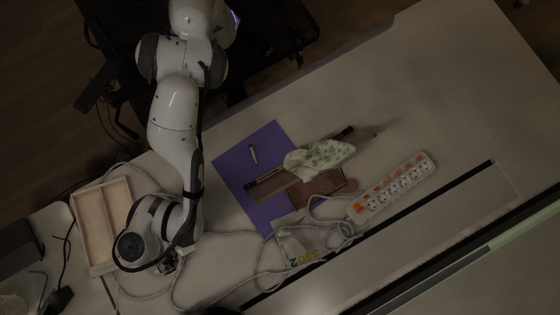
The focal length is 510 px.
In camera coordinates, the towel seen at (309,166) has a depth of 1.4 metres.
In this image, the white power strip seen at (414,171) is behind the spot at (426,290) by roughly 0.5 metres.
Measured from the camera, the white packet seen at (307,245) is 1.6 metres away.
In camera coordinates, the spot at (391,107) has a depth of 1.7 metres.
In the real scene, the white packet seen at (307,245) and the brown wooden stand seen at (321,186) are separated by 0.2 metres, point to point.
